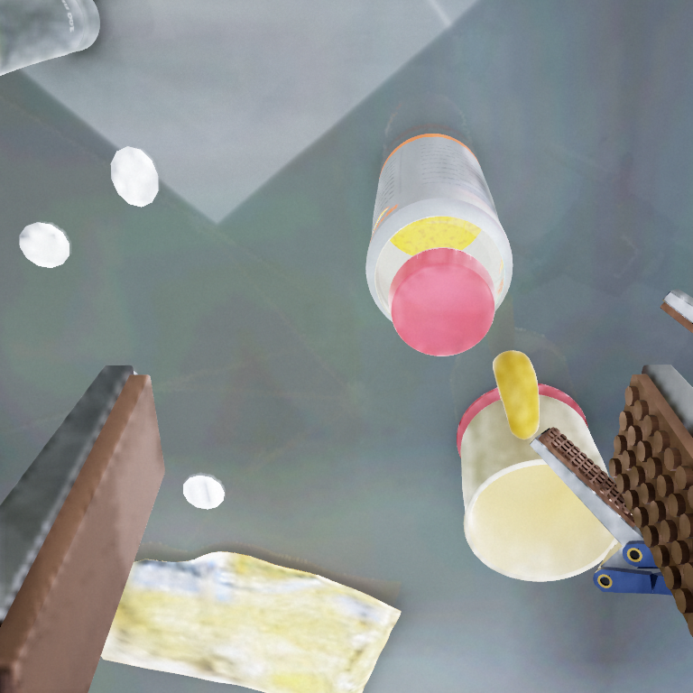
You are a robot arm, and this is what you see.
Operator: How far away from the viewer does point (x=479, y=305) sit? Report lengths in cm.
Robot: approx. 25.0 cm
Operator: Pick the nearer of point (x=464, y=469) and point (x=134, y=535).
Robot: point (x=134, y=535)
Operator: Report the depth value at point (x=309, y=617). Report lengths in cm.
Robot: approx. 57.1 cm
Operator: distance camera point (x=511, y=553)
Report lengths in cm.
Robot: approx. 44.7 cm
